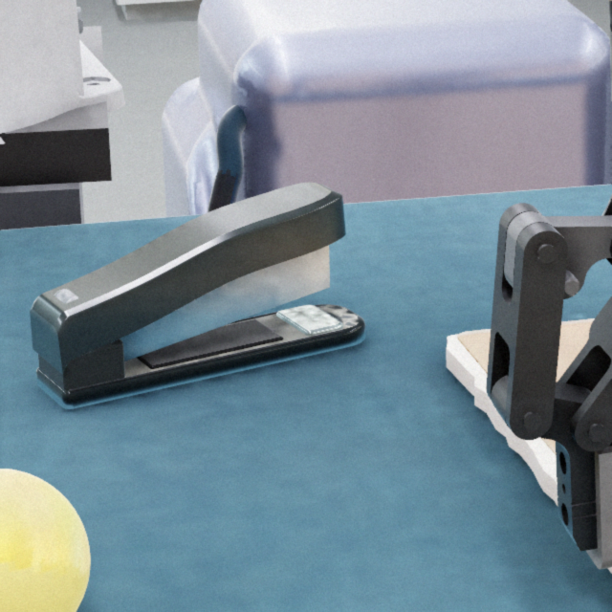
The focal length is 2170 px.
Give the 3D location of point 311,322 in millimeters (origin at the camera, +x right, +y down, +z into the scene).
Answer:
(2, 6, 801)

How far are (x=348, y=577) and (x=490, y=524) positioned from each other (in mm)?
54

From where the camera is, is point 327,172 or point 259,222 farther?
point 327,172

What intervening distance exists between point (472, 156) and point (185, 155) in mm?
188

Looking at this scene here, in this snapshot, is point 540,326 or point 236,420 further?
point 236,420

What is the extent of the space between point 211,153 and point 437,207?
29.8cm

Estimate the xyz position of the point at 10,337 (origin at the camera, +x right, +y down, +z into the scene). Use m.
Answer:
(-0.112, 0.012, 0.819)

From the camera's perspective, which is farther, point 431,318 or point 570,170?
point 570,170

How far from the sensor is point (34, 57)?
1006 millimetres

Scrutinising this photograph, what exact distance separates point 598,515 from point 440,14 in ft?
1.970

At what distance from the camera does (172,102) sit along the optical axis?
1.335m

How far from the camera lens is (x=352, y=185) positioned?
3.739 feet

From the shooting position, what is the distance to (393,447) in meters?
0.718

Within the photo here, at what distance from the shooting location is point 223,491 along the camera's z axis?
69.0 cm

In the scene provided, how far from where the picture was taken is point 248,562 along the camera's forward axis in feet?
2.111

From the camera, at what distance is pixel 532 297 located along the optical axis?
57.0 centimetres

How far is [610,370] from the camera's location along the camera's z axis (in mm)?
586
